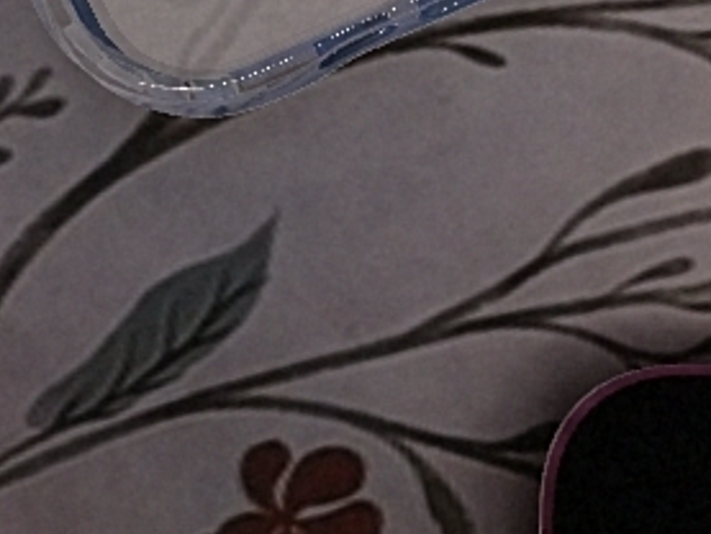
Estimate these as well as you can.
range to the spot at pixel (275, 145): 17 centimeters
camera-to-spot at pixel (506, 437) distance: 16 centimeters
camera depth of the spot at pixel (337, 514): 16 centimeters
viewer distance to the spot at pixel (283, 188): 17 centimeters
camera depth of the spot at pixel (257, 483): 17 centimeters
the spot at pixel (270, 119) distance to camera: 17 centimeters
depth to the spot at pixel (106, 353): 17 centimeters
